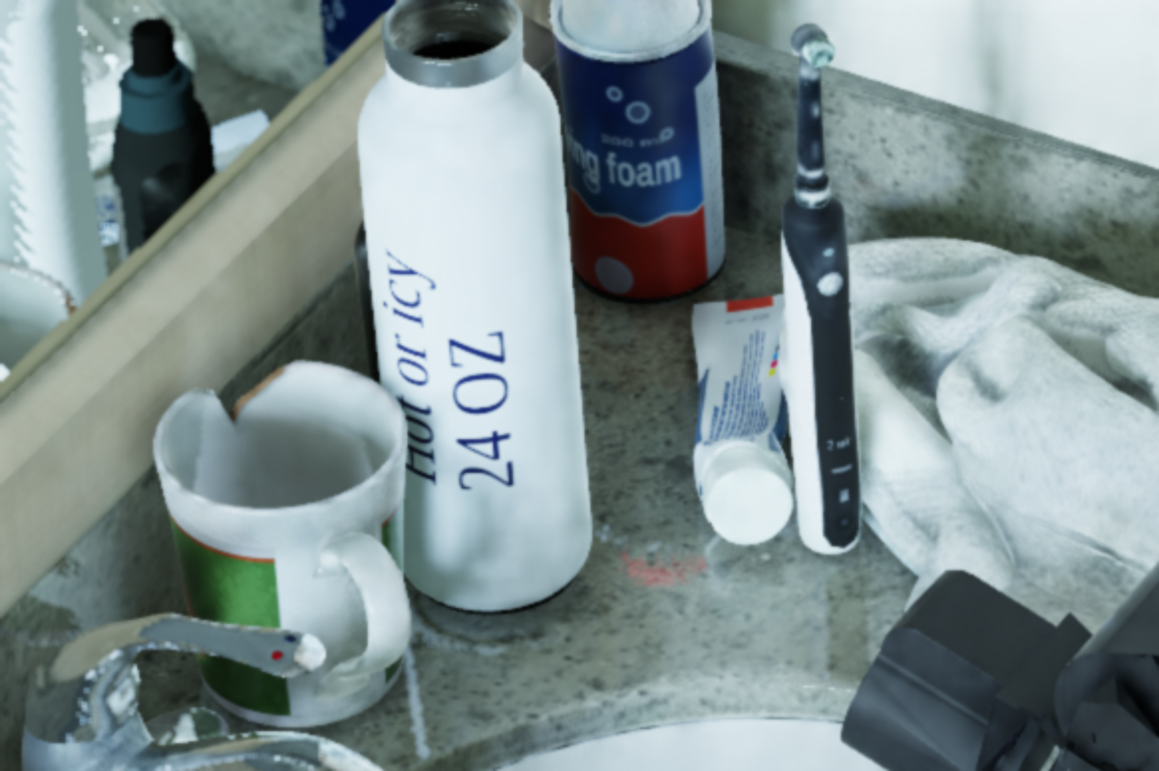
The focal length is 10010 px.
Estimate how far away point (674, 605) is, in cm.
376.1
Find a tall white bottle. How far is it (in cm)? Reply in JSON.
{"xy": [497, 187], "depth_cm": 361.9}
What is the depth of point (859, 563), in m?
3.780
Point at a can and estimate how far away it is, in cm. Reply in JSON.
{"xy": [627, 161], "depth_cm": 386.2}
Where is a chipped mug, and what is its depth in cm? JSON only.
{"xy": [315, 497], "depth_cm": 372.9}
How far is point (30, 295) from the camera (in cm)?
361.6
